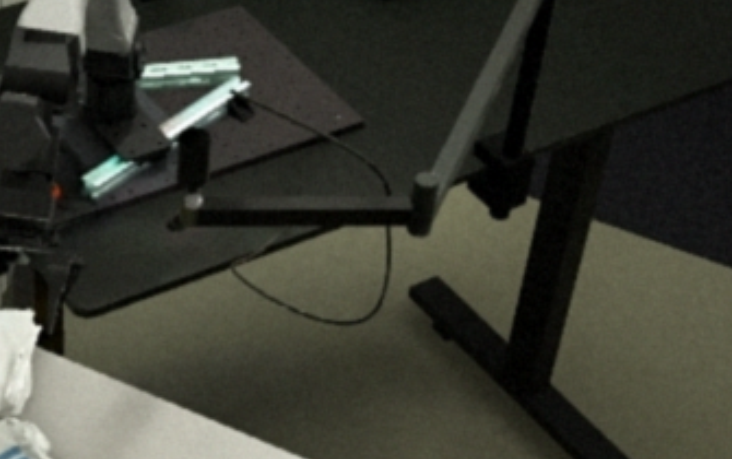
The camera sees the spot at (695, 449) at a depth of 3.33 m.
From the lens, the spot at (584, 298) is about 3.61 m away.
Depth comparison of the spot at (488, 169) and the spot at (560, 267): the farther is the spot at (560, 267).
